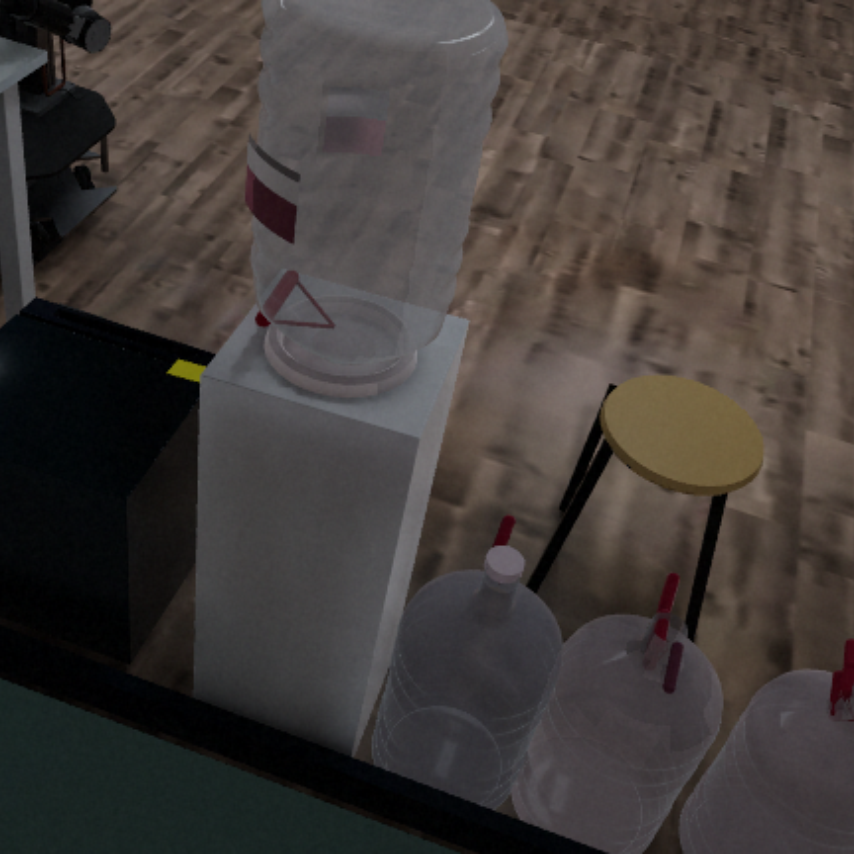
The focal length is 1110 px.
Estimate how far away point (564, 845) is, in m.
1.851
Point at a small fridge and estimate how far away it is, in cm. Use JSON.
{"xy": [89, 455], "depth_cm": 179.9}
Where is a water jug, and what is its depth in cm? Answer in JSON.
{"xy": [396, 121], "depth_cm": 114.6}
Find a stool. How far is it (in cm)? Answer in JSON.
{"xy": [694, 453], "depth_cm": 201.3}
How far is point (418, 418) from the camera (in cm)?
143.8
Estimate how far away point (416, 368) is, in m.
1.511
